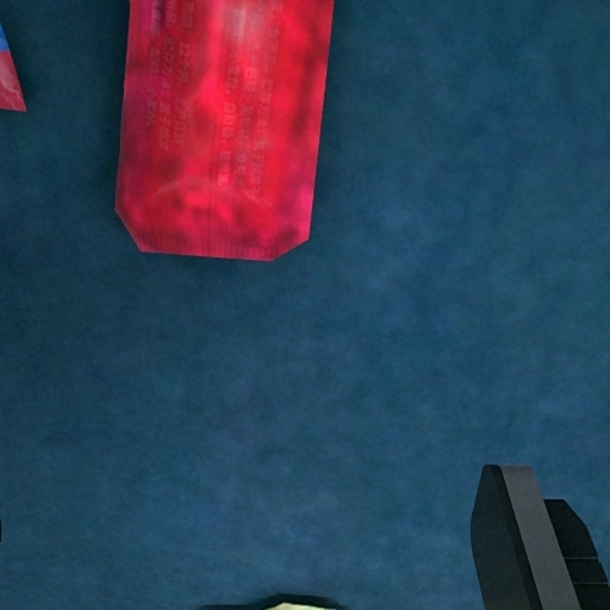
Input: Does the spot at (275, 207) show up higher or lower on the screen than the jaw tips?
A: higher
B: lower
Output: A: higher
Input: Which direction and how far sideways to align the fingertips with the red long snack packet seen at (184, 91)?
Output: Left 1.7 centimeters.
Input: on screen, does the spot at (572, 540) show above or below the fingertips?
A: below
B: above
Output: A: below
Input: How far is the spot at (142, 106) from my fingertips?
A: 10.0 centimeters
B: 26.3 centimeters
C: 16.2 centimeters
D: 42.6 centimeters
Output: A: 10.0 centimeters
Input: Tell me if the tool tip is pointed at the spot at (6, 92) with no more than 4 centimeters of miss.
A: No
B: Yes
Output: A: No
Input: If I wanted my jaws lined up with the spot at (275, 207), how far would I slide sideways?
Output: Right 0.4 centimeters.
